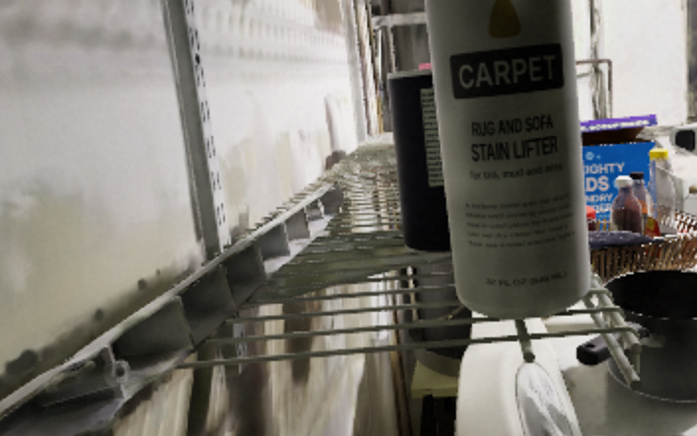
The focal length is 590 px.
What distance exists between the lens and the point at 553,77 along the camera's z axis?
0.28m

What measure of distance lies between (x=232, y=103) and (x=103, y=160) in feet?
0.80

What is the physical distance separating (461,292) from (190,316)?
0.559 feet

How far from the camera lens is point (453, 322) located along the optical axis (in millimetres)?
328

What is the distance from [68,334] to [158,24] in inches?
10.15

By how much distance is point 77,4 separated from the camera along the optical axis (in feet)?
1.35

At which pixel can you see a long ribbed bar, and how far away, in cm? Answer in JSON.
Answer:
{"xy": [87, 399], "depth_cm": 29.6}

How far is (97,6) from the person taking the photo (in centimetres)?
43.3

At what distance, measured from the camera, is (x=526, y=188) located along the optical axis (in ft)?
0.95

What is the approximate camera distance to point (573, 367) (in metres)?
0.85

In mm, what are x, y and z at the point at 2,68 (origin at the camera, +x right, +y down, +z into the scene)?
(-177, -82, 349)

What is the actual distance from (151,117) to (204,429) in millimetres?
269

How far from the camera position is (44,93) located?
37.9 cm

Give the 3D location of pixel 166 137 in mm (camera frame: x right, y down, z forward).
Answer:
(-141, -69, 517)

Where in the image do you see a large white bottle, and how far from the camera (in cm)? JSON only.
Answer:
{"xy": [492, 146], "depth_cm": 28.9}

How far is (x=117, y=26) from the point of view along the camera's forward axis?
455 mm
